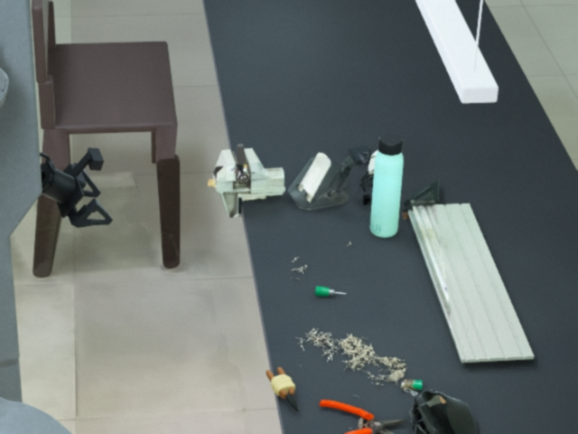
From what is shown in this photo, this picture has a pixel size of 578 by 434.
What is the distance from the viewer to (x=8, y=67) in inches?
96.71

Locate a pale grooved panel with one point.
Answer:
(455, 278)

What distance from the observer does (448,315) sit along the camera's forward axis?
9.982 feet

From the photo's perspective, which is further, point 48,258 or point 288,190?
point 48,258

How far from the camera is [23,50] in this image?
2.45 meters

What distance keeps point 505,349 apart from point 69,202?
90.2cm

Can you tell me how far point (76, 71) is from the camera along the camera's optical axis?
15.180 feet

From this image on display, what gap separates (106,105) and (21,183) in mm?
1909

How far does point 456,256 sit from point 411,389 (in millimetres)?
439

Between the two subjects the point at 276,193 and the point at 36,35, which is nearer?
the point at 276,193

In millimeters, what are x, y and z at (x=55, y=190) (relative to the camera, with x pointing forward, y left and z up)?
(3026, 459, 52)

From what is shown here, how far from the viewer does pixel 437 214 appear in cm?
335.4

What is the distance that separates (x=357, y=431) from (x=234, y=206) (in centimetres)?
80.9

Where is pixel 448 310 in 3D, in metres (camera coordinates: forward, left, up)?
(3.061, -0.317, -0.186)

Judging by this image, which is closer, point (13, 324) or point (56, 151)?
point (13, 324)

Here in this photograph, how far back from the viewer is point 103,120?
14.406 feet

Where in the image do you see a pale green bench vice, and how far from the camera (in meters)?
[241, 179], 3.350 meters

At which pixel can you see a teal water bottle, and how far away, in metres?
(386, 174), 3.221 metres

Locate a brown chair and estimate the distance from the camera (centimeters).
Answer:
(111,87), 455.5 centimeters

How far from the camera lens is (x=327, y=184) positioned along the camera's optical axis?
11.422 feet

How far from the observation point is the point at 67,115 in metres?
4.41
